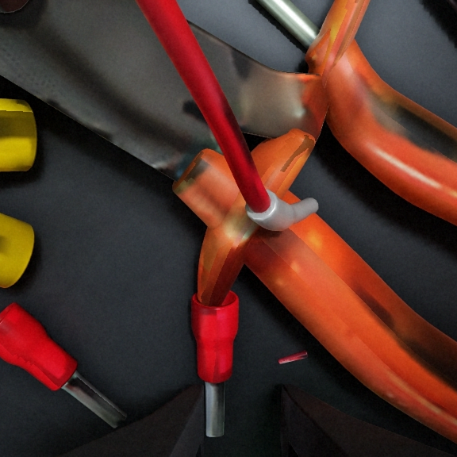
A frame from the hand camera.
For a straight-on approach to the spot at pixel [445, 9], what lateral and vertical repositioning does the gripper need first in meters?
0.042 meters to the right / 0.090 meters up
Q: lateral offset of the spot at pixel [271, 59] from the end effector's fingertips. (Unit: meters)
0.006 meters to the right
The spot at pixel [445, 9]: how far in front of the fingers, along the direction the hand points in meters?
0.008 meters
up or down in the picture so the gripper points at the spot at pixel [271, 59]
up
